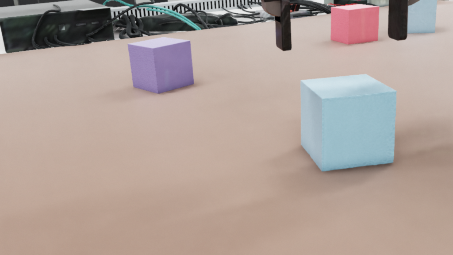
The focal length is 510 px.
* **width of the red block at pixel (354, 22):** 8.4 cm
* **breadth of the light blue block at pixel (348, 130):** 8.0 cm
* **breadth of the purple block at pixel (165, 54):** 8.3 cm
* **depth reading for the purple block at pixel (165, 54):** 65.5 cm
